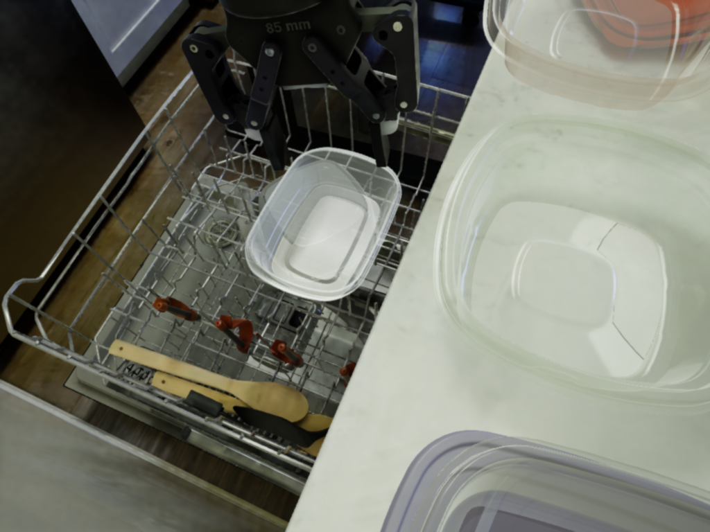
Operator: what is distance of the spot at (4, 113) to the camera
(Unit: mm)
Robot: 1009
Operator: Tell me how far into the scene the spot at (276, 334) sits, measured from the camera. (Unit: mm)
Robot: 1091
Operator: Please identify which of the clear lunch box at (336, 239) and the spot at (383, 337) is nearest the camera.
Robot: spot at (383, 337)
